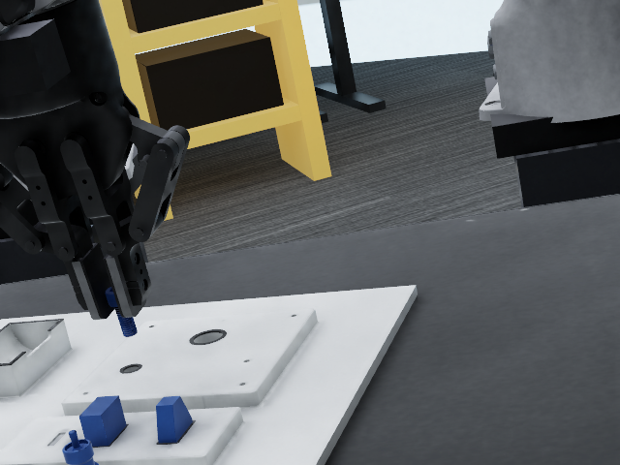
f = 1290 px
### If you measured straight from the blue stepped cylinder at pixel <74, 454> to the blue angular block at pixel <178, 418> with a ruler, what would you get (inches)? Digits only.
2.3

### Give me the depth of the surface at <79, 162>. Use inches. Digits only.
25.4

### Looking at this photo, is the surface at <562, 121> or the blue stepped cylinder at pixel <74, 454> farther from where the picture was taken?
surface at <562, 121>

